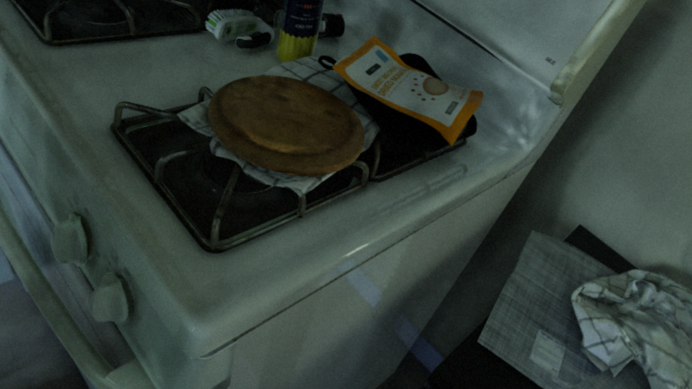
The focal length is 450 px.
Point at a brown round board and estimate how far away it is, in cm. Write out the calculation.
Pixel: (324, 144)
Endpoints: (209, 103), (362, 147)
Apparent span = √((362 − 209)² + (147 − 103)²) = 159 px
Physical span ≈ 17.9 cm
Depth = focal length × physical span / apparent span = 450 × 17.9 / 159 = 50.7 cm
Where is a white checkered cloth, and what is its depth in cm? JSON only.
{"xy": [662, 343], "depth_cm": 67.0}
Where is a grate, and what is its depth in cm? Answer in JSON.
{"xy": [144, 171], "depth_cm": 47.2}
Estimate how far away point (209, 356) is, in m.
0.39
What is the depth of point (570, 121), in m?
0.88
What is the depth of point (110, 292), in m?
0.42
